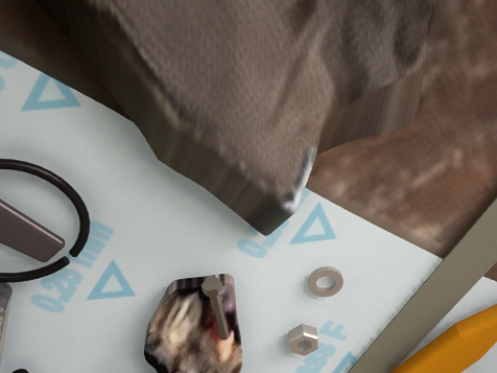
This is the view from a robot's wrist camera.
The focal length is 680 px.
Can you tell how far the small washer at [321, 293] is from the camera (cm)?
about 28 centimetres

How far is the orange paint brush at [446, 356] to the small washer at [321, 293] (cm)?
about 6 centimetres

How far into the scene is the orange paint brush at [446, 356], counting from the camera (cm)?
about 29 centimetres

